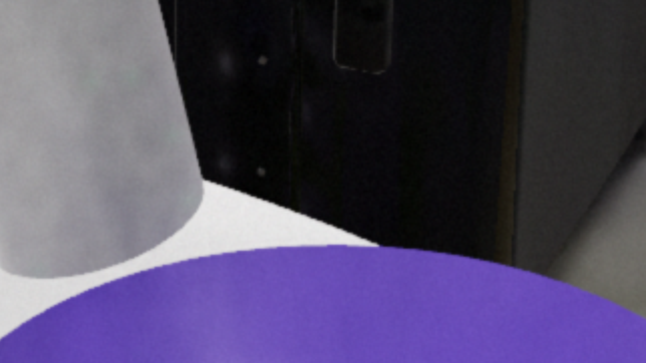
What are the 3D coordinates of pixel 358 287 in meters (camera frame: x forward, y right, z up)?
(0.924, 0.009, -0.027)

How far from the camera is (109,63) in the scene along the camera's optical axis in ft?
2.636

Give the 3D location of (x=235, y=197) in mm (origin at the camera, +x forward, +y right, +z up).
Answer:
(1047, -25, -5)

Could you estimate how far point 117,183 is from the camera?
2.673ft

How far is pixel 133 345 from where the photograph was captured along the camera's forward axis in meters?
0.908

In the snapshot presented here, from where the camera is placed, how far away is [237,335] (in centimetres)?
91.9

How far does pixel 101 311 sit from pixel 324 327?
0.188 ft

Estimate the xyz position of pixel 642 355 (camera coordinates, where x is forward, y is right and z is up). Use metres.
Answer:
(0.898, 0.078, -0.042)

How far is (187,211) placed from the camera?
83.2 centimetres

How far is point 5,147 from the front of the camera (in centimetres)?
80.8

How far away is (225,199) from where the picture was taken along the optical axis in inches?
41.19

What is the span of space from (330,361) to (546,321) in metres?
0.055

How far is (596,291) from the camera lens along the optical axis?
7.861 ft

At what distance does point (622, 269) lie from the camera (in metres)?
2.420
